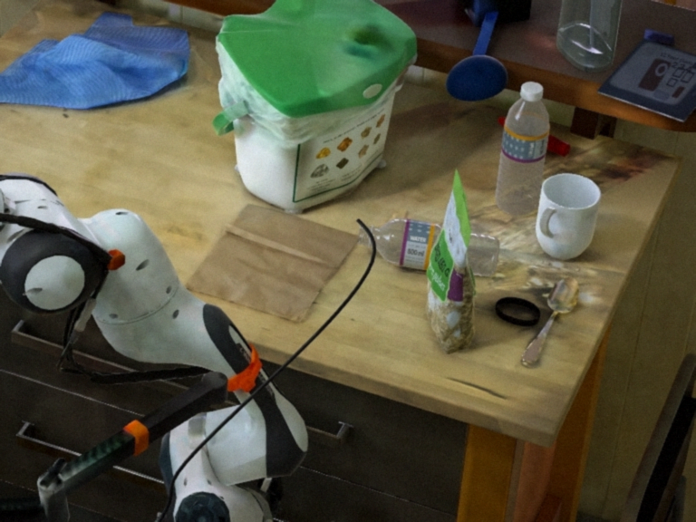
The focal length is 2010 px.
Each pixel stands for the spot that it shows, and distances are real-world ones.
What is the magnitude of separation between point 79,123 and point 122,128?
65 mm

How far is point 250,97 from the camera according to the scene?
2.707 m

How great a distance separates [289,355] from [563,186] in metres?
0.471

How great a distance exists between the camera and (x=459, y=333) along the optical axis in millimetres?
2584

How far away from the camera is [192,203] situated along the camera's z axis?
282.4cm

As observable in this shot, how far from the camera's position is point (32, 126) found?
294.8cm

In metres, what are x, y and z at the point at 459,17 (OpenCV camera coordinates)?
(0.164, -0.356, 2.948)

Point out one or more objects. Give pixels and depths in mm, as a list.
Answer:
- brown paper sheet (277, 254): 2742 mm
- food pouch (456, 229): 2524 mm
- bin (326, 121): 2713 mm
- water bottle (529, 128): 2750 mm
- blue cloth (96, 69): 3007 mm
- white mug (559, 198): 2786 mm

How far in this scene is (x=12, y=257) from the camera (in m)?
2.216

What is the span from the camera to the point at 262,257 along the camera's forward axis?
2.733 meters

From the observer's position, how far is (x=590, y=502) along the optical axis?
3541 millimetres

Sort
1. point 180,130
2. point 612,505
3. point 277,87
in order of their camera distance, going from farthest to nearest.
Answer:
point 612,505 > point 180,130 > point 277,87

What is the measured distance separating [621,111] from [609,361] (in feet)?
2.086

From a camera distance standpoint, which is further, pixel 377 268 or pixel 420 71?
pixel 420 71

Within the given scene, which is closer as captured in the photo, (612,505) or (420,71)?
(420,71)

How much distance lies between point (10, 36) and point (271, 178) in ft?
1.931

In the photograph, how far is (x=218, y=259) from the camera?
2.724 meters

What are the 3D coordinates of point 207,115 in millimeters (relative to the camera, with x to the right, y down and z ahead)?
(-210, -216, 2997)
